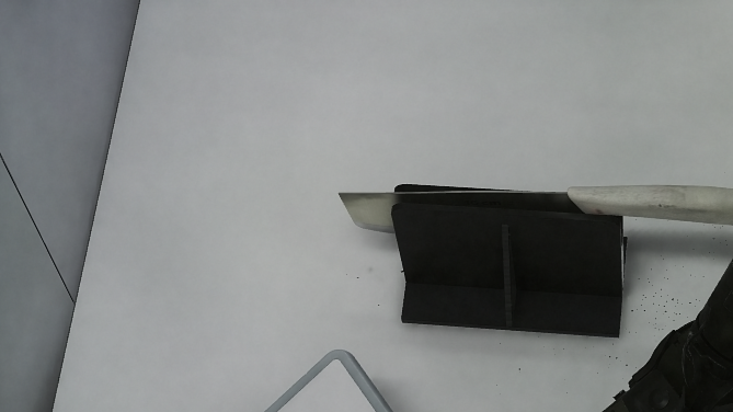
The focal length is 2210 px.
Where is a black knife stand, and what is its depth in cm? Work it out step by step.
Position in the image: (519, 248)
Edges: (401, 261), (624, 276)
Apparent size = √((624 - 401)² + (276 - 261)²) = 224 px
Real size ≈ 15.9 cm
Depth = focal length × real size / apparent size = 2210 × 15.9 / 224 = 156.9 cm
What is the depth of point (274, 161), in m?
1.69
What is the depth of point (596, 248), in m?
1.52
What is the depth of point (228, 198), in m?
1.68
